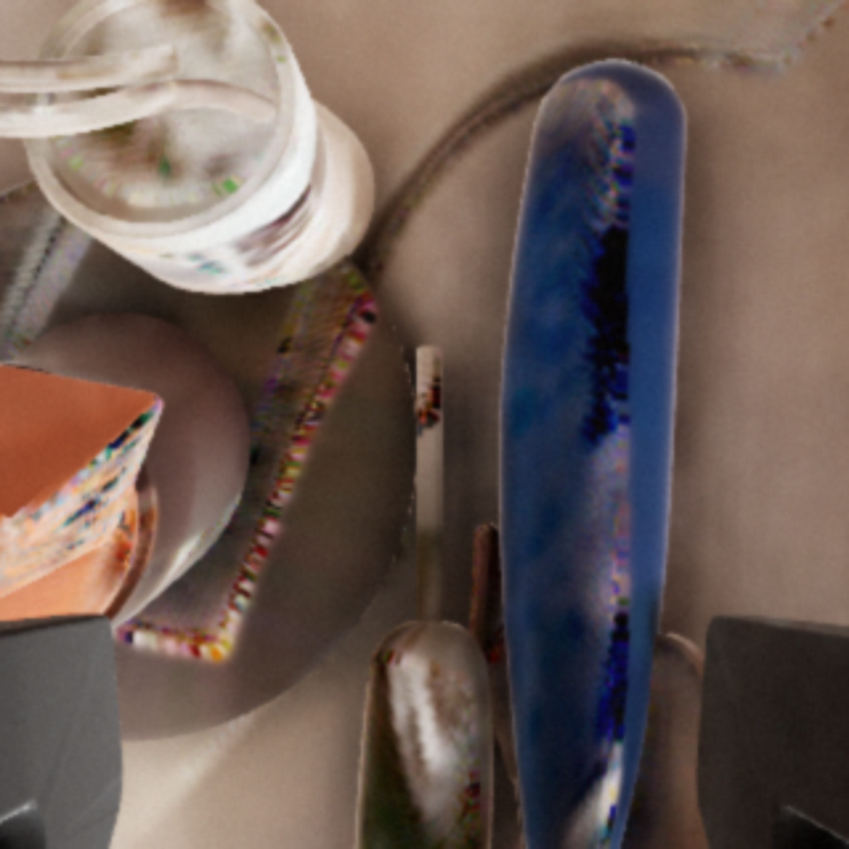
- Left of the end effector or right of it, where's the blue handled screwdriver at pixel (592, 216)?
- Right.
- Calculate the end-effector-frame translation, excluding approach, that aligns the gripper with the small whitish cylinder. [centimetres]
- Left by 1.4 cm; up by 3.7 cm.
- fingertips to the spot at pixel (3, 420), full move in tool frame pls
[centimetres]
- Left by 4.1 cm; up by 1.3 cm; forward by 3.4 cm.
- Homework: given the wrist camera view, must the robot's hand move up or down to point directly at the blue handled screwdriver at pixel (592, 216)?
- Up.
